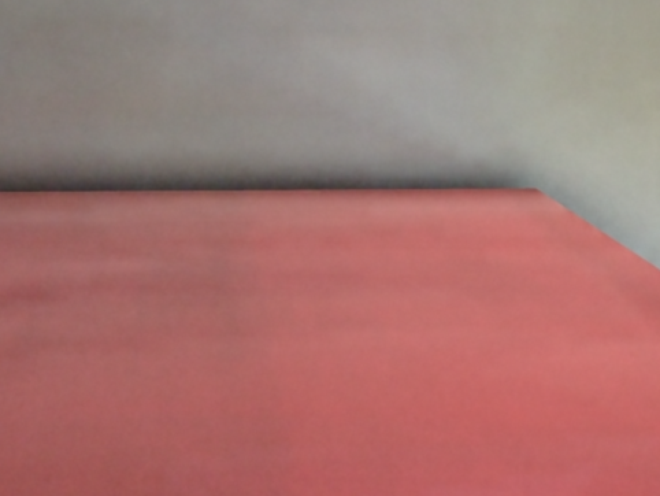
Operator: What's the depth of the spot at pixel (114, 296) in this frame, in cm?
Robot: 9.1 cm
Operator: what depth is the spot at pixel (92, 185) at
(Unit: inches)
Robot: 5.3 in
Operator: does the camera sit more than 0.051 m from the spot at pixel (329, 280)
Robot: yep
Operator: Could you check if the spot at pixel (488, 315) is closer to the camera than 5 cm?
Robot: nope
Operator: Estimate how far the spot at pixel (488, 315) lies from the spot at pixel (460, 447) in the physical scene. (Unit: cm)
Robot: 2.5 cm
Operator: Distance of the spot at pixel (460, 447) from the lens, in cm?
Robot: 6.3 cm
